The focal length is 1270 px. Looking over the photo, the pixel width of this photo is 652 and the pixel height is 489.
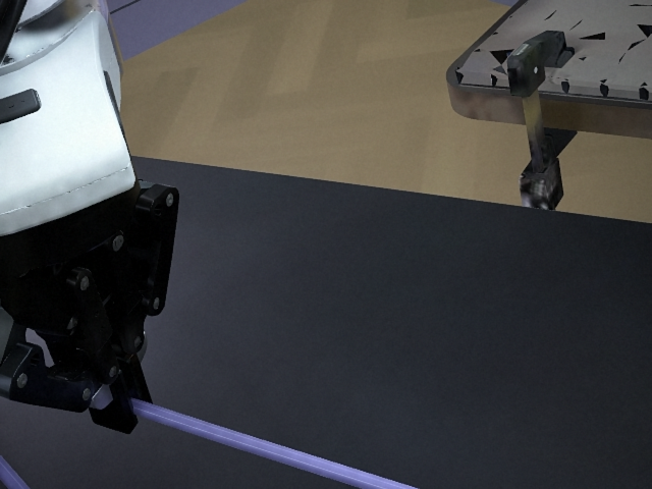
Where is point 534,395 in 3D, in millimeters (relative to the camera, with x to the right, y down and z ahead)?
(115, 84, 703)

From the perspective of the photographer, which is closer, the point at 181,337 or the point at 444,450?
the point at 444,450

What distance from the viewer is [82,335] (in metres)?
0.53

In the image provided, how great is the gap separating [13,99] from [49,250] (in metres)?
0.08

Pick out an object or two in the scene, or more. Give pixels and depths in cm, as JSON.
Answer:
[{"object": "purple hanger", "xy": [141, 411], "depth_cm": 57.9}]

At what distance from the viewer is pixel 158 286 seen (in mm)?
572

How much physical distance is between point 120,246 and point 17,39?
0.441ft

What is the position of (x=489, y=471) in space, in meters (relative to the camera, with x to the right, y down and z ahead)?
(0.085, 0.118, 0.663)

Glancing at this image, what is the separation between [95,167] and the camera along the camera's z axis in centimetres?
40.1

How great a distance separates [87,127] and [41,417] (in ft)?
1.39

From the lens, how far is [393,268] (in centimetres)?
83.7

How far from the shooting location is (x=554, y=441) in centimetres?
67.0

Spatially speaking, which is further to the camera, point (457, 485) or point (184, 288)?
point (184, 288)

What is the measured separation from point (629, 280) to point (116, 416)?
342 millimetres

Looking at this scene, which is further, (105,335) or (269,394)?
(269,394)

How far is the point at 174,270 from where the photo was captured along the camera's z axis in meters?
0.90

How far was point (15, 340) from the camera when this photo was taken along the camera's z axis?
501 mm

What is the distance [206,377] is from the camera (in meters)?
0.79
